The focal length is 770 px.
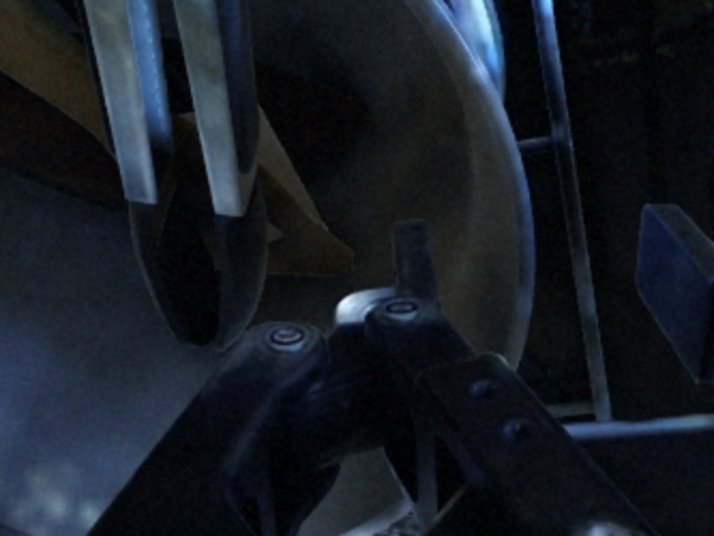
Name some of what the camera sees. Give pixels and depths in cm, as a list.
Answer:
- metal wire rack (582,273): 30.0 cm

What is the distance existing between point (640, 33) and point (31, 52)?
7.99 inches

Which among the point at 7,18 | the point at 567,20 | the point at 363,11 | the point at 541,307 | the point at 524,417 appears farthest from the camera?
the point at 541,307

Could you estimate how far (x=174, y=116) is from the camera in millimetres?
212

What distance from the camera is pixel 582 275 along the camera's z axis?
0.30 m

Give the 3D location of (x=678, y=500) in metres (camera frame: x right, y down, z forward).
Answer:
(0.036, 0.026, 0.085)

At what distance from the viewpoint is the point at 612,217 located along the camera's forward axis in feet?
1.01

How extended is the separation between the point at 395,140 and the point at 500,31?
58 mm

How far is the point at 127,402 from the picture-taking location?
269 millimetres

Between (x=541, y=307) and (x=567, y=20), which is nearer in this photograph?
(x=567, y=20)

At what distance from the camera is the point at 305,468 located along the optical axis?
123 mm

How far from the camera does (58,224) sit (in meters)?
0.29

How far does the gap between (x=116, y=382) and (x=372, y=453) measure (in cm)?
10.1

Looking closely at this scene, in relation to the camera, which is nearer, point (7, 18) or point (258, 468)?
point (258, 468)

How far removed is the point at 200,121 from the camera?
0.17m

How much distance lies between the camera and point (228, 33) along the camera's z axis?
152mm

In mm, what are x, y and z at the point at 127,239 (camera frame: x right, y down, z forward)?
(-87, -11, 302)

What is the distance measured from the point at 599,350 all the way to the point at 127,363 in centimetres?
18.5
